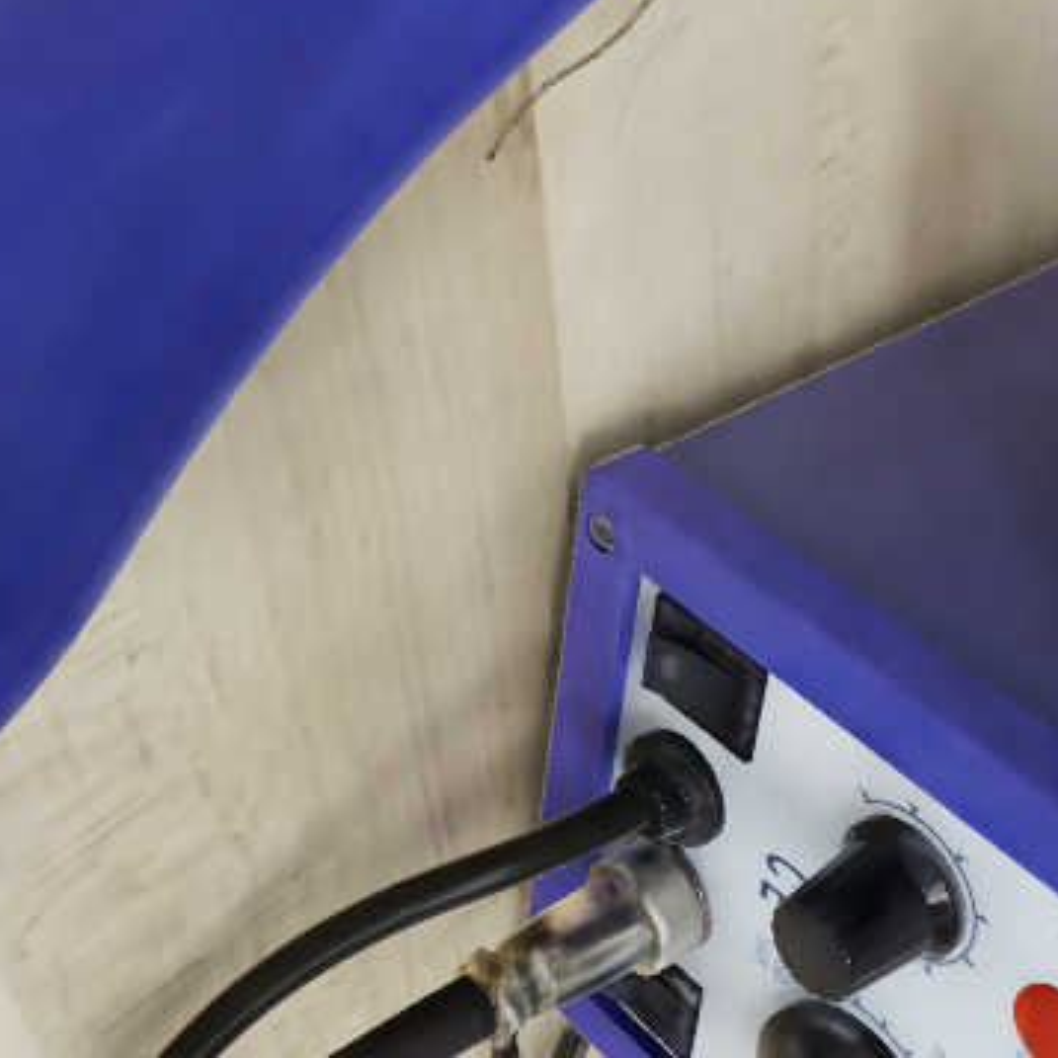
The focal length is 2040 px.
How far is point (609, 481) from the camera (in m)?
0.257
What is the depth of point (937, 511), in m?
0.257
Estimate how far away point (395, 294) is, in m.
0.230
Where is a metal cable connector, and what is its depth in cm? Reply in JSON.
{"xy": [579, 958], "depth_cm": 26.3}
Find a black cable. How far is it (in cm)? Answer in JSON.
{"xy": [271, 988], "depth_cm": 25.7}
